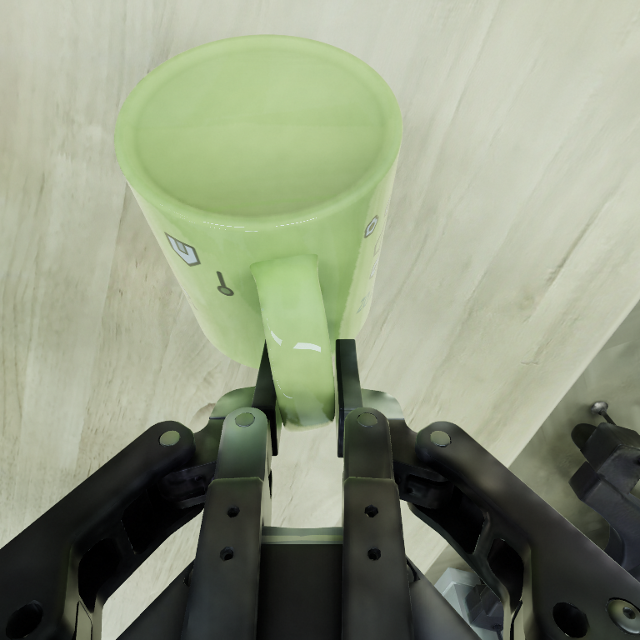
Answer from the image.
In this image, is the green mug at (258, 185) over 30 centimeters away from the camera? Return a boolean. false
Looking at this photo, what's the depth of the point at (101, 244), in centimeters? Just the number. 31.0
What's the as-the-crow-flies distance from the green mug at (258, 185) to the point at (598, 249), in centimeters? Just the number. 28.9
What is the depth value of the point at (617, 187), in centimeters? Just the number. 29.3
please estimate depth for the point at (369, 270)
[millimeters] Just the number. 159
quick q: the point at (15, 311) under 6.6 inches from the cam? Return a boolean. false
